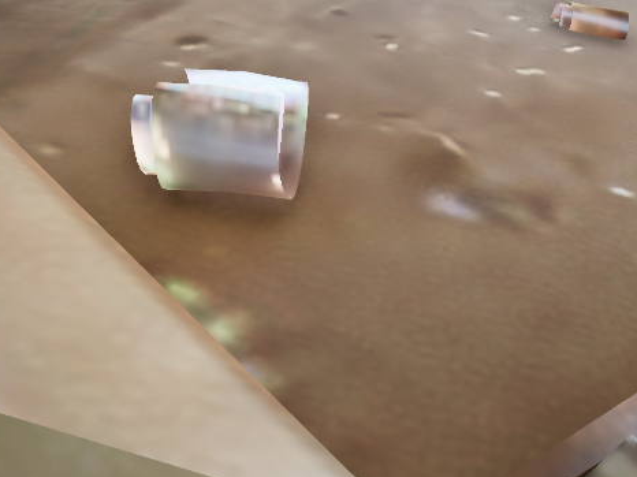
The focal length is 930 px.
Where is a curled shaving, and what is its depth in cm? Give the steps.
Location: (584, 18)
Edges: (552, 13), (628, 26)
Apparent size = sqrt((628 - 552)**2 + (26 - 13)**2) = 77 px
Actual size ~ 2.6 cm
Depth = focal length * actual size / apparent size = 930 * 2.6 / 77 = 31.4 cm
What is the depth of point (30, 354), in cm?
8.3
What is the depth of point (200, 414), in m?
0.080
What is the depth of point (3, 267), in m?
0.092
